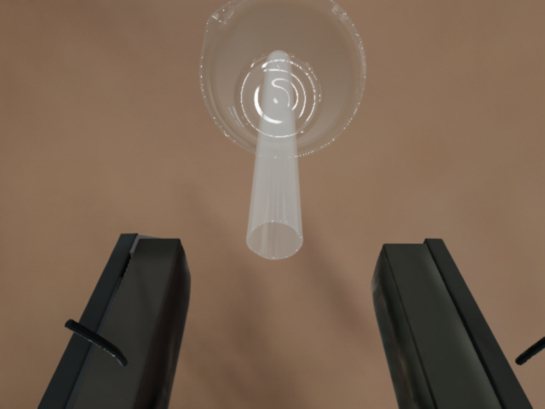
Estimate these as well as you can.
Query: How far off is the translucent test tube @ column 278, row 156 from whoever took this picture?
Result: Seen from the camera, the translucent test tube @ column 278, row 156 lies at a depth of 13.0 centimetres.
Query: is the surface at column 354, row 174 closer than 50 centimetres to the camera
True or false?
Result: true
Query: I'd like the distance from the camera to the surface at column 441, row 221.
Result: The camera sees the surface at column 441, row 221 at a depth of 27.4 centimetres.
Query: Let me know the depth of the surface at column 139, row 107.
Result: From the lens, the surface at column 139, row 107 is about 25.6 centimetres away.
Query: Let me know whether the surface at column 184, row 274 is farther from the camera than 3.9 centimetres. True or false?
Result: true
